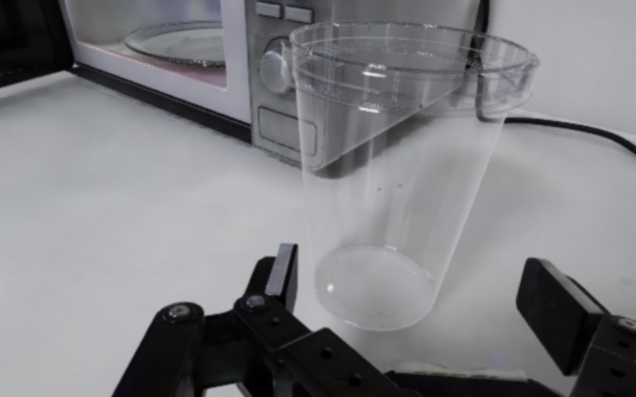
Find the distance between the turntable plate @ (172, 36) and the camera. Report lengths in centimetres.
56.2 centimetres.
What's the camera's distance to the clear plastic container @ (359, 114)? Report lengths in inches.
5.6 inches.
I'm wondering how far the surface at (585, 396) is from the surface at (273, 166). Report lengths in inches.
12.0 inches.
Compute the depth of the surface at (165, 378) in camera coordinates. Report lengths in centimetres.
8.3 centimetres.
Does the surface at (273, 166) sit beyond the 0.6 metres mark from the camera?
Nope.
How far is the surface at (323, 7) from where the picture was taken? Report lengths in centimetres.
25.7 centimetres.
